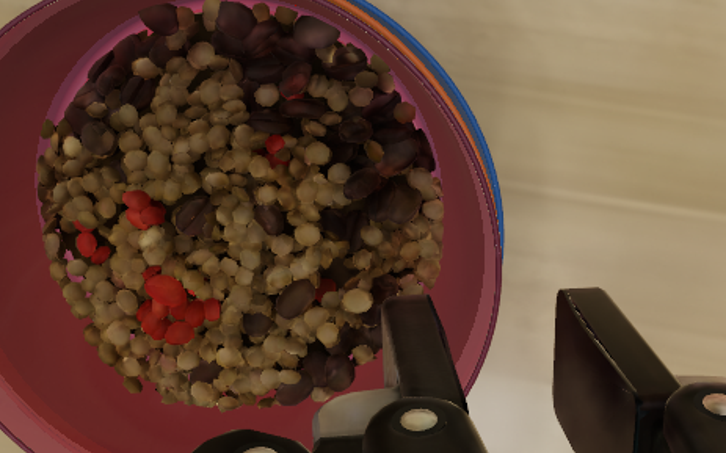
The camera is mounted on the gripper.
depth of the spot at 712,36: 10 in.
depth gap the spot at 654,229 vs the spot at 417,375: 5 in.
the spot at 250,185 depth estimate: 9 in.
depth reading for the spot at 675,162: 10 in.
